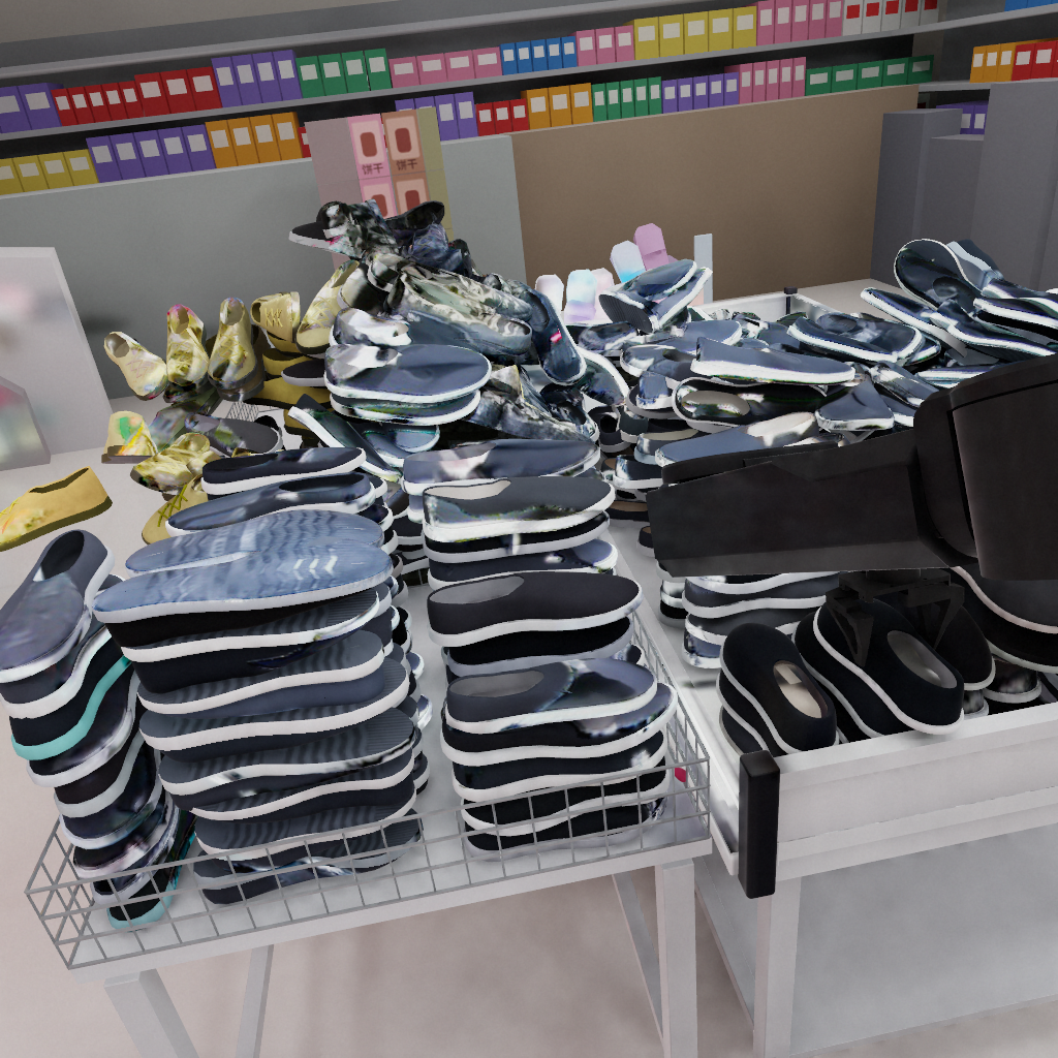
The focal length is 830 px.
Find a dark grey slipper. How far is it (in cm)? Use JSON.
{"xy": [487, 509], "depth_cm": 107.7}
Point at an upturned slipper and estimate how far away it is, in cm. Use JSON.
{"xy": [215, 602], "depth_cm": 78.4}
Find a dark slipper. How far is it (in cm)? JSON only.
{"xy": [27, 623], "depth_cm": 84.0}
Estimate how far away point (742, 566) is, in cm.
67.0
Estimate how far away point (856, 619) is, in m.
0.909
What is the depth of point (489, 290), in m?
1.604
